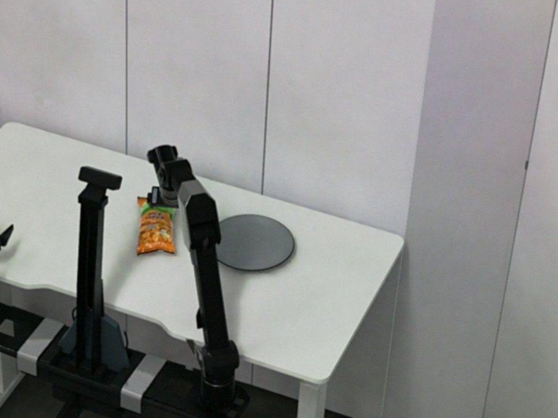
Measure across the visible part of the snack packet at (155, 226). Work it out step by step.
Actual size ≈ 8.5 cm
Edge pixels: (139, 226), (172, 227)
Size in pixels = √((172 - 139)² + (227 - 226)²) = 33 px
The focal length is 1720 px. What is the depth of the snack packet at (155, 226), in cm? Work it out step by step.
Depth = focal length · actual size / size in pixels = 1720 · 8.5 / 33 = 443.0 cm
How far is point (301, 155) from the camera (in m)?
4.51
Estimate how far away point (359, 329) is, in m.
4.78
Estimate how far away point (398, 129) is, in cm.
433.1
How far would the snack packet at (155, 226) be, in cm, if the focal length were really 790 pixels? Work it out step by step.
Depth = focal length · actual size / size in pixels = 790 · 8.5 / 33 = 203.5 cm
